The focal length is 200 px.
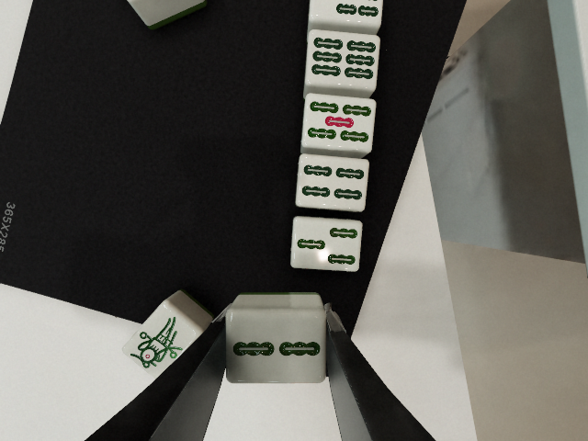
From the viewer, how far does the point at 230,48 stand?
138mm

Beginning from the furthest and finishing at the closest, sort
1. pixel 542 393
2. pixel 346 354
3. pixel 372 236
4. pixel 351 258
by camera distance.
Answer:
pixel 542 393, pixel 372 236, pixel 351 258, pixel 346 354

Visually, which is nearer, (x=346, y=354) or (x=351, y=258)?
(x=346, y=354)

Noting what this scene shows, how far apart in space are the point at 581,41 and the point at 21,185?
429 millimetres

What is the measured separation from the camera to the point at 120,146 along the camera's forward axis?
140 millimetres

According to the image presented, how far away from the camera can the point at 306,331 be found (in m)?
0.085

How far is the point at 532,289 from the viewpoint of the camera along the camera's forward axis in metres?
0.938

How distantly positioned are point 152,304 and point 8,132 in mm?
157

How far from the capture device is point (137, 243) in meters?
0.144

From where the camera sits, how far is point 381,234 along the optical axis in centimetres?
14.7

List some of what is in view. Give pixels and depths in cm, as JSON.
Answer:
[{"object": "white mahjong tile", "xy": [289, 349], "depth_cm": 8.5}]

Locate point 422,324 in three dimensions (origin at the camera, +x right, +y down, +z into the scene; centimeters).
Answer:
(10.1, 8.3, 15.6)

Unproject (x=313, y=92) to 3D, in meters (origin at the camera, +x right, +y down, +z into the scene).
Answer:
(0.013, -0.083, 0.127)

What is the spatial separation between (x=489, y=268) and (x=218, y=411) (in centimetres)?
125.1

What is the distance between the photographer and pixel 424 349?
6.18 inches

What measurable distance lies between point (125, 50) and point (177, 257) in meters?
0.149

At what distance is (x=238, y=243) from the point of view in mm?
145
